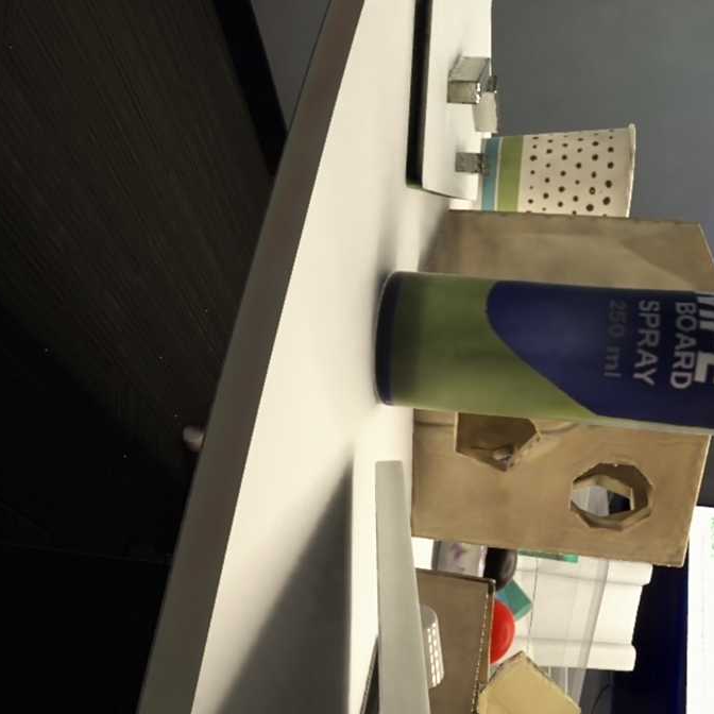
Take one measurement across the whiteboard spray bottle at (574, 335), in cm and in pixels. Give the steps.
Real size ≈ 4.8 cm
Opposite edges: (569, 421), (577, 284)
Apparent size = √((577 - 569)² + (421 - 284)²) = 137 px
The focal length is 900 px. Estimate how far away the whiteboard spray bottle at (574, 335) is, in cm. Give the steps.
Depth = focal length × real size / apparent size = 900 × 4.8 / 137 = 31.5 cm
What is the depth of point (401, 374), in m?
0.318
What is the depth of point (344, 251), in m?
0.258
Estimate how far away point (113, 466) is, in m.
1.865
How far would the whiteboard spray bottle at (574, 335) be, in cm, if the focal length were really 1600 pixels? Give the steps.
Depth = focal length × real size / apparent size = 1600 × 4.8 / 137 = 56.1 cm
